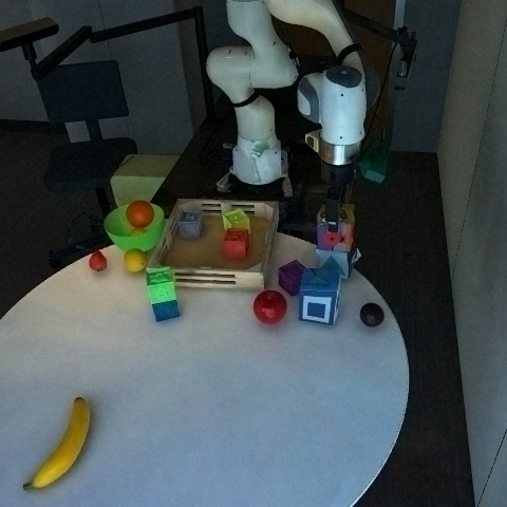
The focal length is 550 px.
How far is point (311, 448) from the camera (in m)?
0.978
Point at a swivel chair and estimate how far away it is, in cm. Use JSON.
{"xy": [80, 166], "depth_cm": 269.1}
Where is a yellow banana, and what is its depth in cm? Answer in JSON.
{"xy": [72, 445], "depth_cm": 95.5}
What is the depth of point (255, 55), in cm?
145.3
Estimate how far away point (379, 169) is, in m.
1.115
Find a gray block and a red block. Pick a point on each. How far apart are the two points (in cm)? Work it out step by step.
Gray block: pixel (191, 225), depth ≈ 143.8 cm
Red block: pixel (235, 249), depth ≈ 138.0 cm
Difference in the image plane ≈ 13.5 cm
Depth difference = 143.8 - 138.0 = 5.8 cm
Straight-line distance = sqrt(difference in the image plane^2 + depth difference^2) = sqrt(13.5^2 + 5.8^2) = 14.7 cm
